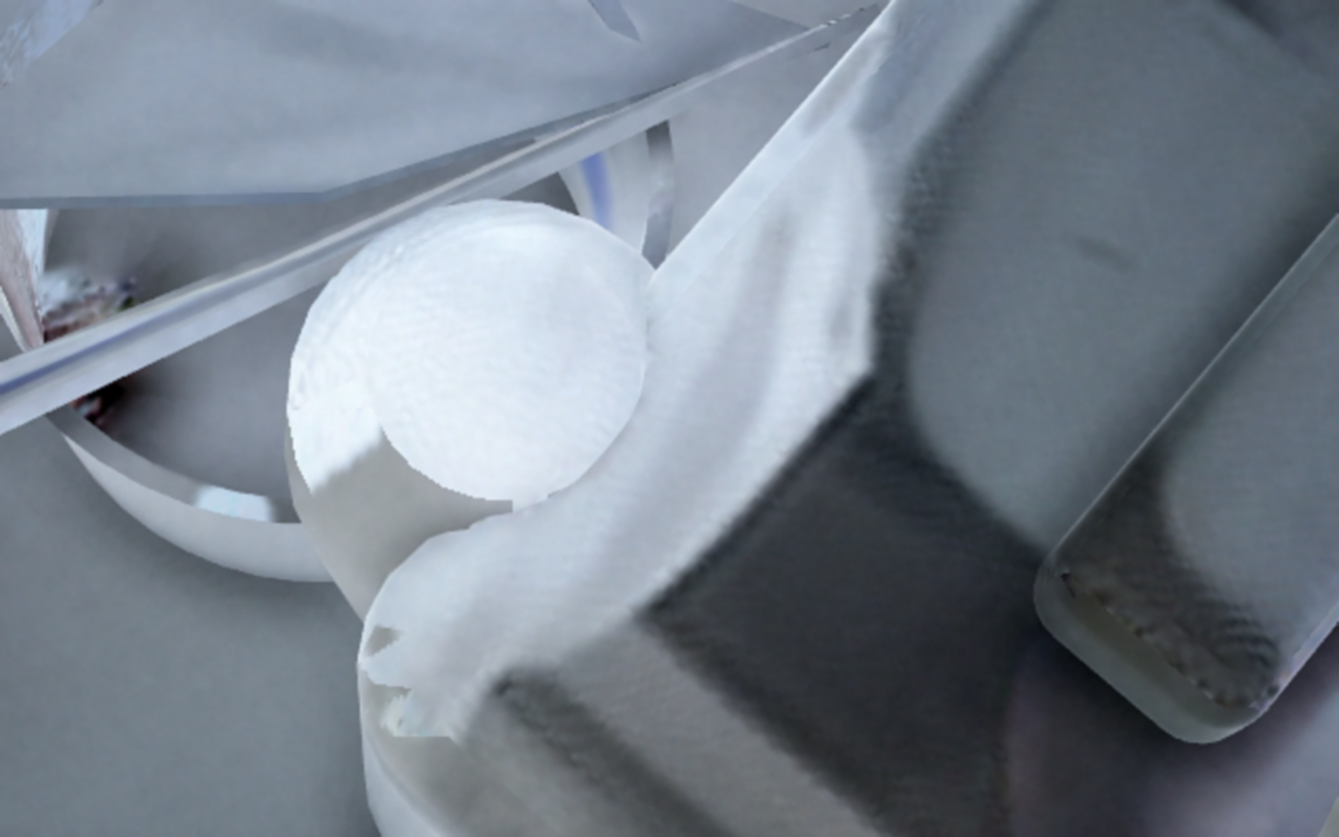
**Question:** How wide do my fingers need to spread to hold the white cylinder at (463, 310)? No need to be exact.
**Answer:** 5 cm

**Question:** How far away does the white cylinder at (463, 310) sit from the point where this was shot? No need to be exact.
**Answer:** 34 cm

